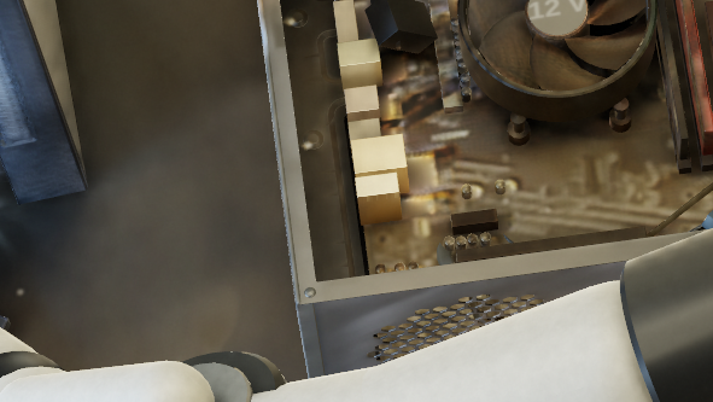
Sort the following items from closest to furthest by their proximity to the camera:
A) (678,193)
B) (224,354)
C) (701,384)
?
(701,384)
(224,354)
(678,193)

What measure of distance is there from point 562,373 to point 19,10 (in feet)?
1.754

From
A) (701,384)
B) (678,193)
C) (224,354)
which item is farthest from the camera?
(678,193)

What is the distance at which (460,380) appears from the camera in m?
1.400

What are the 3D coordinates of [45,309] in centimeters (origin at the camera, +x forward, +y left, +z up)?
(197.2, 16.4, -5.7)

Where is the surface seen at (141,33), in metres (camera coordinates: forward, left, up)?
(2.042, 0.117, 0.091)

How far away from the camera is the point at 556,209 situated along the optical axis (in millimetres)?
1953

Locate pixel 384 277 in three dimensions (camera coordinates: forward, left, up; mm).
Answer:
(1753, -13, -36)

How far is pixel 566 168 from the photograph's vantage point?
1962 millimetres

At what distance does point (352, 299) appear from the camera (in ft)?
5.749

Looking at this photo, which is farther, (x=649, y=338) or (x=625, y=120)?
(x=625, y=120)

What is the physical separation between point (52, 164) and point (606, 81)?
295 millimetres

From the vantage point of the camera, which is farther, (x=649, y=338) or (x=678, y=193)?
(x=678, y=193)

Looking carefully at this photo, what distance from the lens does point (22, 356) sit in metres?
1.563

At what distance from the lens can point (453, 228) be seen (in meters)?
1.943

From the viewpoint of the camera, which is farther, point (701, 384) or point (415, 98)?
point (415, 98)

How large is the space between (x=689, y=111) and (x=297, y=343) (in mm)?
240

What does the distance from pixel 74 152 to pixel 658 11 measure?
315 millimetres

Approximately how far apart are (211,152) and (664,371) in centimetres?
67.7

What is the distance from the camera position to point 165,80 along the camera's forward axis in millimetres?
2027

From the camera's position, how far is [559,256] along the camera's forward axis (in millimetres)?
1752

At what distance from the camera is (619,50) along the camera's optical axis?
6.363 feet

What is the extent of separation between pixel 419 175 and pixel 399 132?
0.090ft
